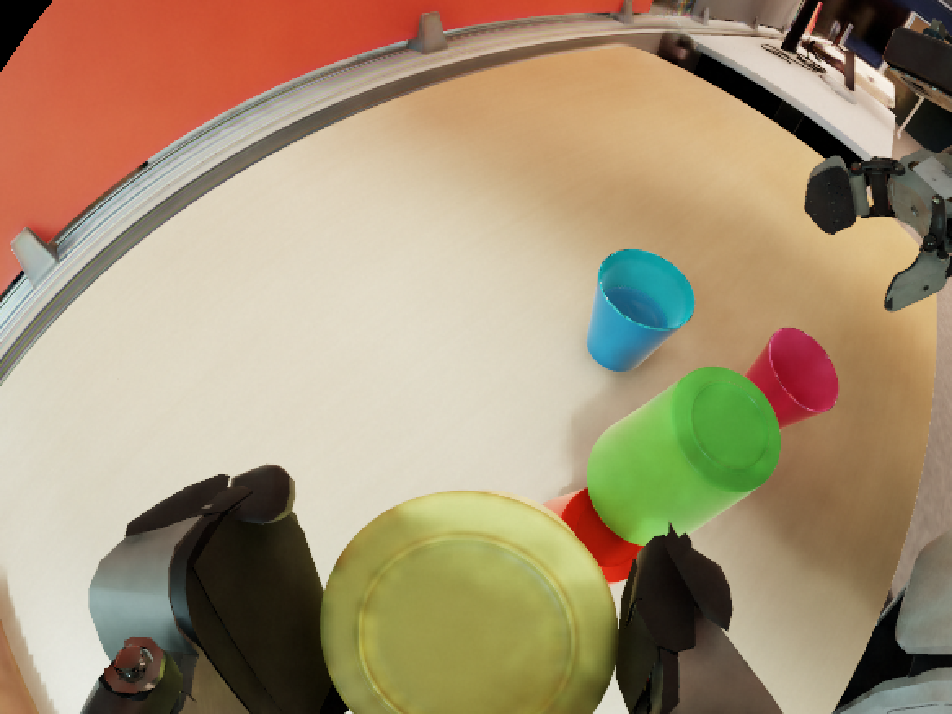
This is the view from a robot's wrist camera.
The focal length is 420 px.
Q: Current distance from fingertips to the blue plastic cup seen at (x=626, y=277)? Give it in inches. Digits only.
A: 11.4
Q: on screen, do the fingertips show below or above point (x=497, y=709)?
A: Above
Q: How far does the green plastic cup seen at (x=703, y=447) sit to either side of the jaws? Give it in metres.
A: 0.077 to the right
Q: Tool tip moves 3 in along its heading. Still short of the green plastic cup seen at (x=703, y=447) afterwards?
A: No
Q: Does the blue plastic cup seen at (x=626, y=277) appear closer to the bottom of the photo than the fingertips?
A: No
